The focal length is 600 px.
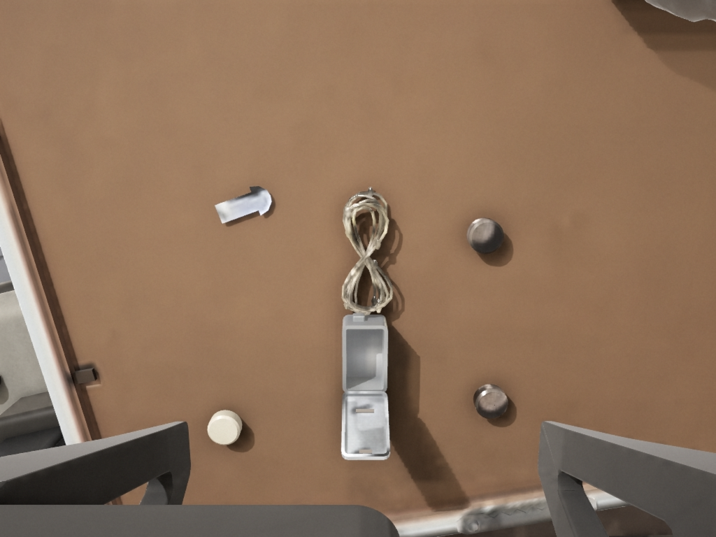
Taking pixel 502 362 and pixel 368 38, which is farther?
pixel 502 362

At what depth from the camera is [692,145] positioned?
7.75 inches

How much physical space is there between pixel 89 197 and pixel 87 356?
0.056 meters

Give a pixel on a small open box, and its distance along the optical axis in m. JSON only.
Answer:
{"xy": [359, 417], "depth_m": 0.197}

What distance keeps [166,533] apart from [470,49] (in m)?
0.165

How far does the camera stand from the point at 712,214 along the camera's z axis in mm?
202

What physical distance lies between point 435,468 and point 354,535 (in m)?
0.165

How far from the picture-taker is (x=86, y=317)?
20.9cm

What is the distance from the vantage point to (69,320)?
8.26 inches

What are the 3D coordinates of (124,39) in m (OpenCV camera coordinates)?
(-0.073, -0.071, 0.188)

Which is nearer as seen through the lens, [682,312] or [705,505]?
[705,505]

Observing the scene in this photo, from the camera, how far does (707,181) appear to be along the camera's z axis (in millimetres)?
200

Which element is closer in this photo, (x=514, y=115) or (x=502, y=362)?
(x=514, y=115)

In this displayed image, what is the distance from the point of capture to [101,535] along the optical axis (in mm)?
71

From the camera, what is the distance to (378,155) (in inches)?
7.75

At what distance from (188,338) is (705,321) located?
0.594 ft

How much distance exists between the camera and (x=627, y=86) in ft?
0.631

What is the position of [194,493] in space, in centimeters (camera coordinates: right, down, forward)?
(-6.1, 8.4, 22.6)
